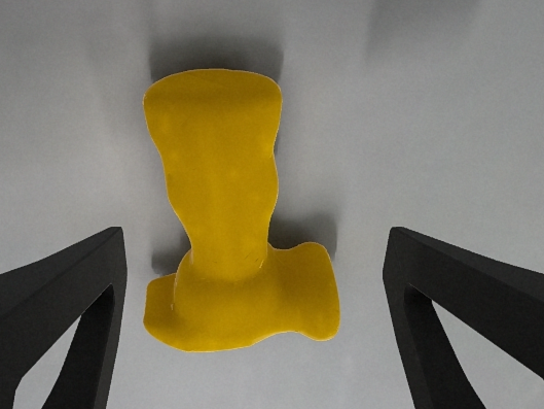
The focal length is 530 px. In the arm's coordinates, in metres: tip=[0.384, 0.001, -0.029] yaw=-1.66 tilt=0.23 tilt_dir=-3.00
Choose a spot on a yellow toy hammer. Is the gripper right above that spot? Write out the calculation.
Yellow toy hammer: at (221, 186)
Where the gripper would land: (242, 149)
Error right in the picture: about -0.006 m
Error up in the picture: about -0.013 m
Picture right, in the arm's axes = (cos(yaw), sin(yaw)) = (cos(-1.66), sin(-1.66)) = (-0.089, -0.996)
Picture up, in the arm's axes = (-sin(yaw), cos(yaw)) = (0.996, -0.089)
Move = error right * picture right + error up * picture up = -0.006 * (-0.089, -0.996) + (-0.013) * (0.996, -0.089) = (-0.012, 0.007) m
Target = tip + move = (0.384, 0.001) + (-0.012, 0.007) = (0.372, 0.008) m
Length of the move = sqrt((-0.012)^2 + 0.007^2) = 0.014 m
Lined up (within 0.02 m)? 0.014 < 0.02, so yes
